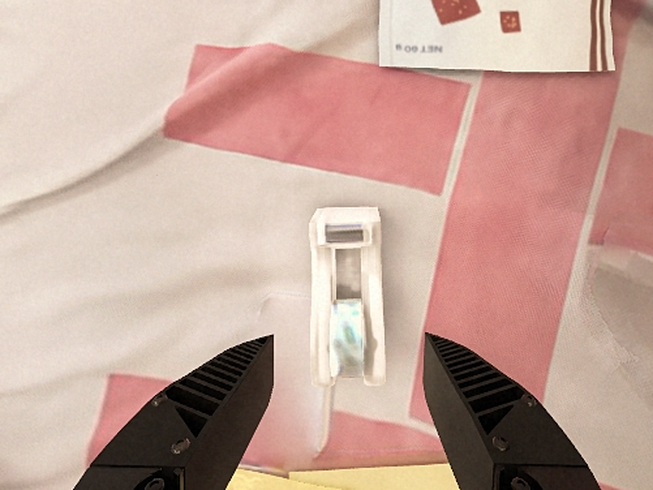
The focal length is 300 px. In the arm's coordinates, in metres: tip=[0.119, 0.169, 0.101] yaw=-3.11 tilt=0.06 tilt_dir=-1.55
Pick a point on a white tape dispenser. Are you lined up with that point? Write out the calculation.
White tape dispenser: at (346, 231)
Spot straight below the gripper: (351, 325)
Gap right in the picture ≈ -0.003 m
Gap up in the picture ≈ 0.053 m
Picture right, in the arm's axes = (cos(yaw), sin(yaw)) = (cos(-3.11), sin(-3.11)) = (-1.000, -0.032)
Picture up, in the arm's axes = (-sin(yaw), cos(yaw)) = (0.032, -1.000)
Move = gap right × picture right + gap up × picture up = -0.003 × (-1.000, -0.032) + 0.053 × (0.032, -1.000) = (0.005, -0.053) m
Target = tip + move = (0.119, 0.169) + (0.005, -0.053) = (0.124, 0.116) m
Length of the move = √(0.005² + (-0.053)²) = 0.053 m
Lined up (within 0.02 m)? 0.053 ≥ 0.02, so no
